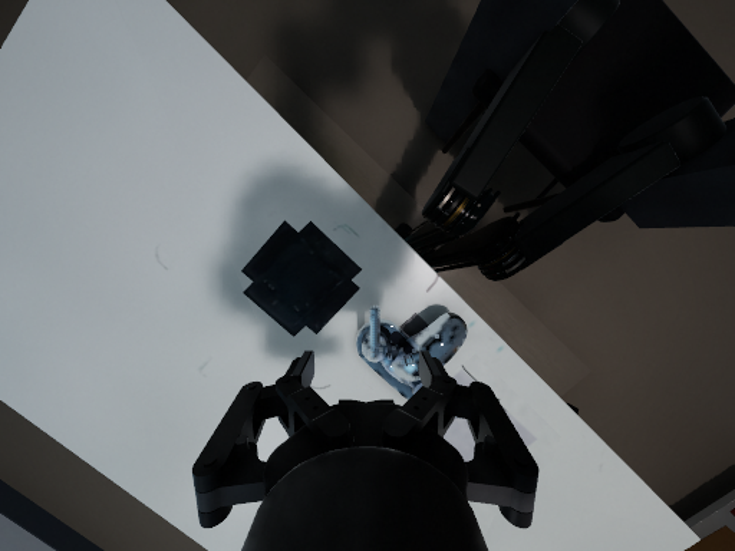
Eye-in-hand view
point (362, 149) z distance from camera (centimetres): 97.6
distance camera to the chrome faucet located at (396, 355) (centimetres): 31.2
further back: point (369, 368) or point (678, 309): point (678, 309)
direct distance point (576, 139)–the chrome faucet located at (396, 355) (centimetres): 69.2
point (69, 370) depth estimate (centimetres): 35.7
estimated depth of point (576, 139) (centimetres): 57.7
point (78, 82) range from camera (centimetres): 29.1
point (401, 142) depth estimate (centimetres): 96.9
